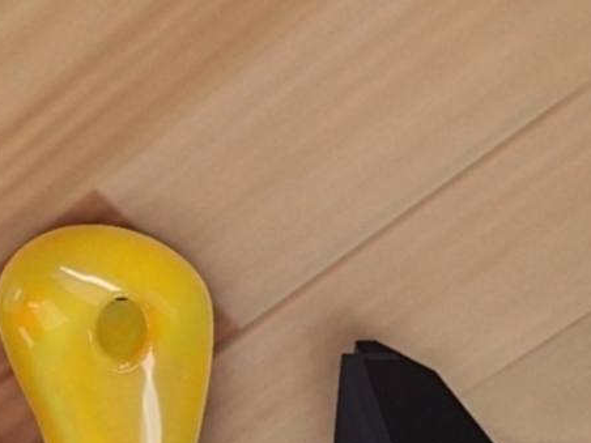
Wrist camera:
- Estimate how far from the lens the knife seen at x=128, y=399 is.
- Somewhere near 5.6 inches.
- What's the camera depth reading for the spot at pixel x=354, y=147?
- The depth is 5.7 inches.
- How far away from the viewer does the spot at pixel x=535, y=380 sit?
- About 6.6 inches from the camera.
